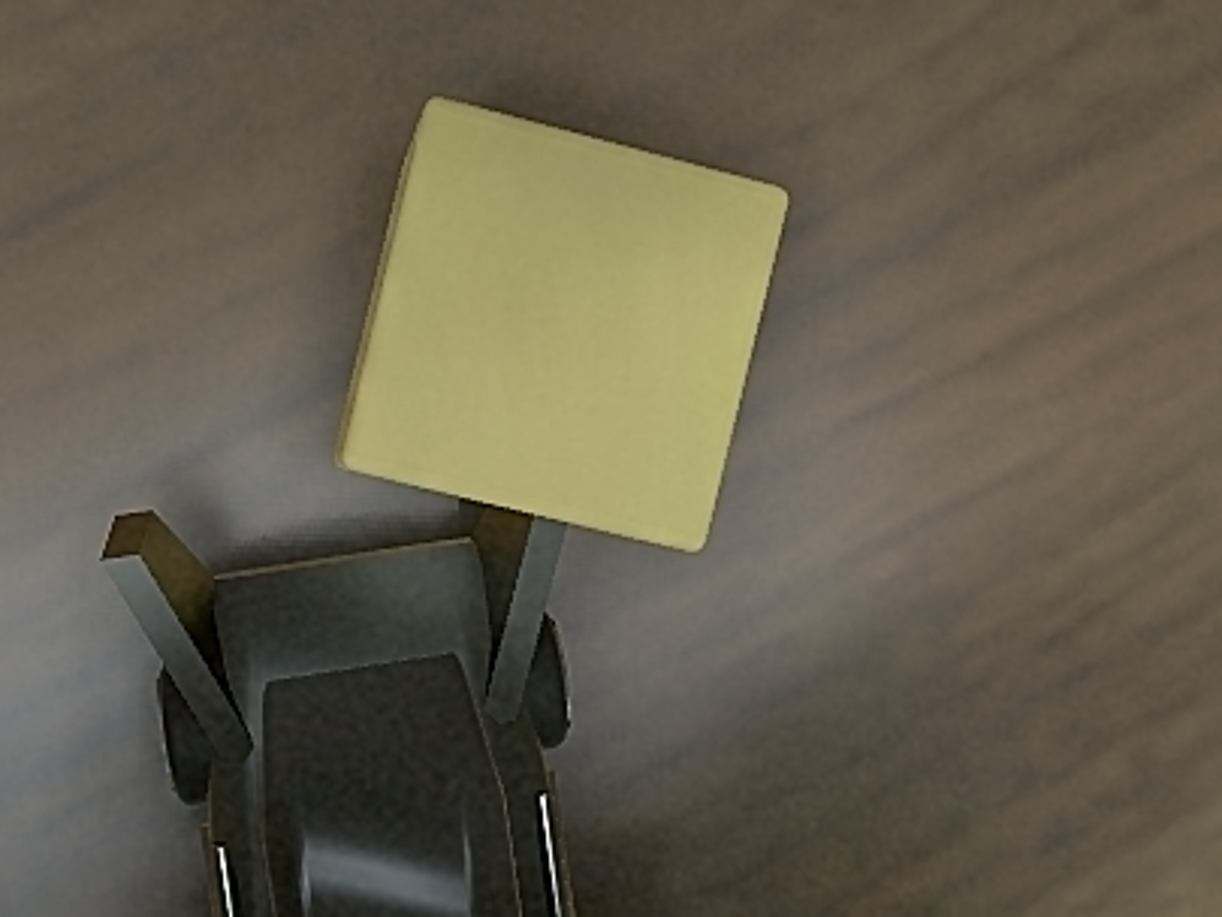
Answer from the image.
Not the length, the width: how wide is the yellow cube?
0.026 m
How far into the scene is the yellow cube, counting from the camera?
0.114 m
